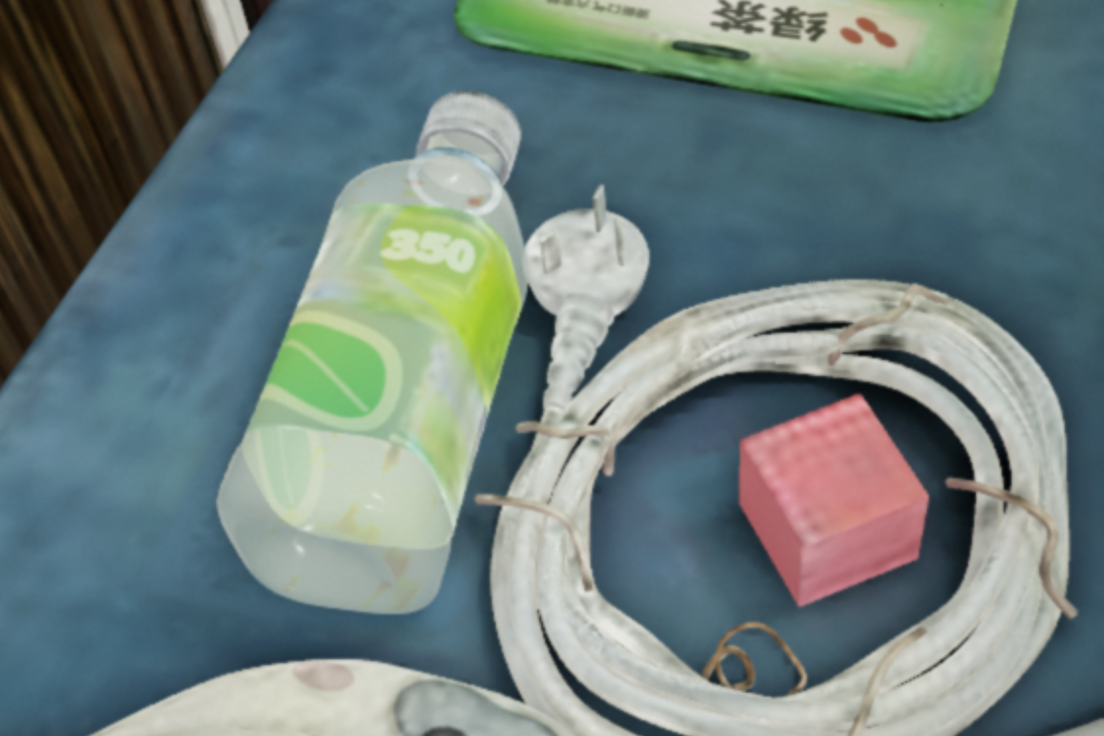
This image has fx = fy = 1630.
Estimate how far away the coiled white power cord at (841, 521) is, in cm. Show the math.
Physical size ≈ 14.5 cm
Edges: (527, 458), (1068, 567)
Size in pixels = √((1068 - 527)² + (567 - 458)²) = 552 px
Depth = focal length · physical size / size in pixels = 1630 · 14.5 / 552 = 42.8 cm
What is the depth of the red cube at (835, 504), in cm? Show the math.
Physical size ≈ 4.6 cm
Edges: (800, 417), (866, 578)
Size in pixels = √((866 - 800)² + (578 - 417)²) = 174 px
Depth = focal length · physical size / size in pixels = 1630 · 4.6 / 174 = 43.1 cm
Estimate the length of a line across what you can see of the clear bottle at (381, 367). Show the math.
Physical size ≈ 6.2 cm
Edges: (283, 338), (491, 399)
Size in pixels = √((491 - 283)² + (399 - 338)²) = 217 px
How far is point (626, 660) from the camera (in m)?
0.41
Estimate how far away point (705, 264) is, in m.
0.51
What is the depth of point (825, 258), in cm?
51.0
